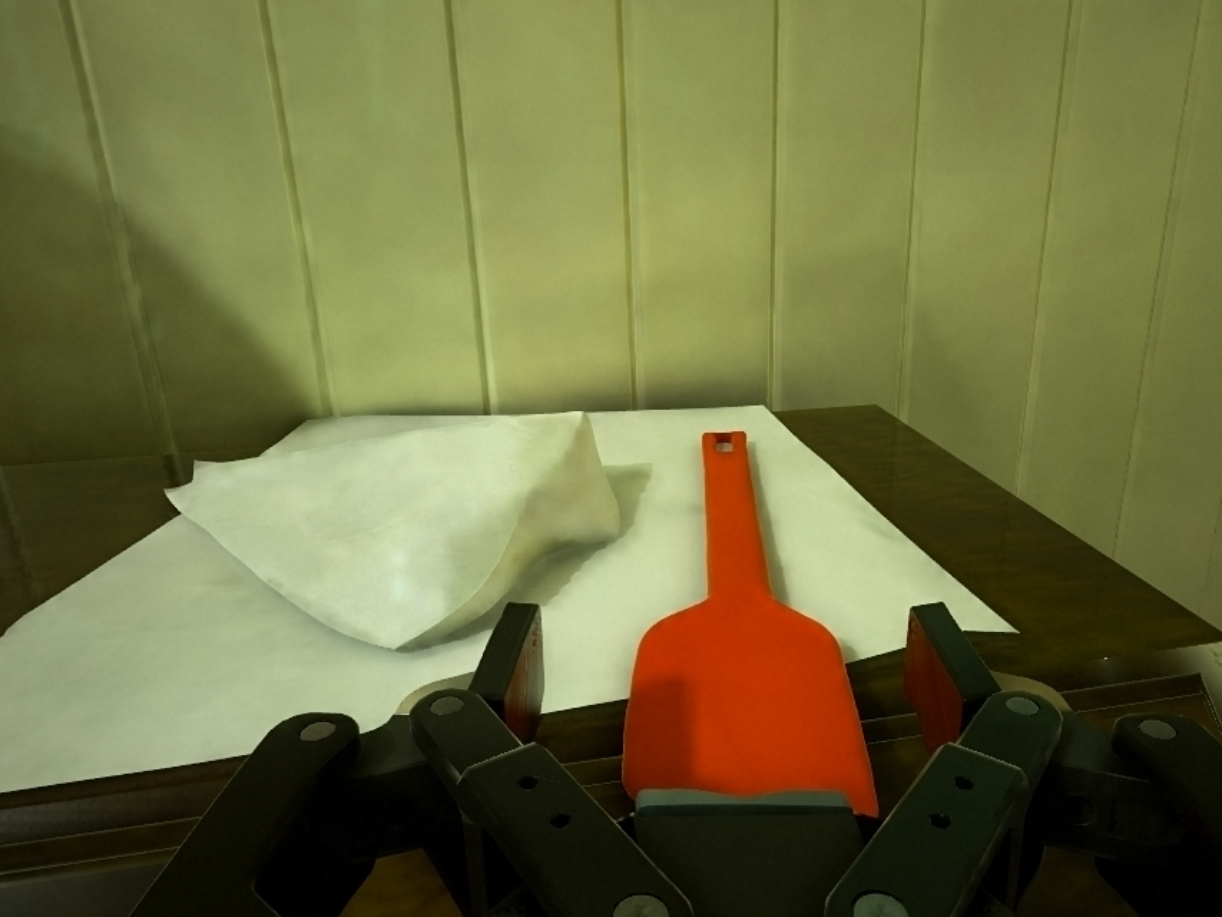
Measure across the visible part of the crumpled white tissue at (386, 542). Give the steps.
Physical size ≈ 13.4 cm
Edge pixels: (242, 562), (618, 511)
Apparent size = √((618 - 242)² + (562 - 511)²) = 379 px
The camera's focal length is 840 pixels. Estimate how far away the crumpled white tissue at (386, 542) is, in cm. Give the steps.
Distance from the camera = focal length × physical size / apparent size = 840 × 13.4 / 379 = 29.7 cm
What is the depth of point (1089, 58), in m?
0.482
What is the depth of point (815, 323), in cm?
49.8
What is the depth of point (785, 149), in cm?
46.3
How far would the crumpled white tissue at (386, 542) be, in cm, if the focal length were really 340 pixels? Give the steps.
Distance from the camera = focal length × physical size / apparent size = 340 × 13.4 / 379 = 12.0 cm
